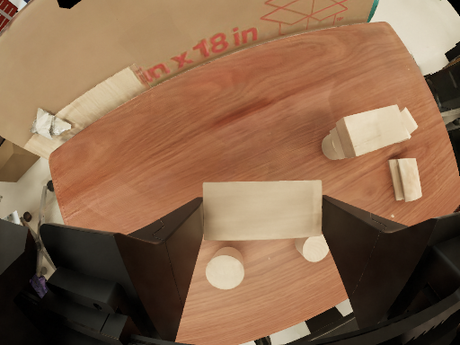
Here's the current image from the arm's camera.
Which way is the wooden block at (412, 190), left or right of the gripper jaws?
right
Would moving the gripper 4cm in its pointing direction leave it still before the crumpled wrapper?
Yes.
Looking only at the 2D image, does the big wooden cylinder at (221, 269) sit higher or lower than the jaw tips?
Lower.
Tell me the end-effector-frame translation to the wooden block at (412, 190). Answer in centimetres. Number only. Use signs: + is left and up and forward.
[-19.3, -2.6, 7.0]
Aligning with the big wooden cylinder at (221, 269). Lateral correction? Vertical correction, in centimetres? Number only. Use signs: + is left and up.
[2.4, -7.0]
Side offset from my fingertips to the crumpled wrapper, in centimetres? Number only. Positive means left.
27.9
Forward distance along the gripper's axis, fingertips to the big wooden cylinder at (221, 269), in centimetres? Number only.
2.1
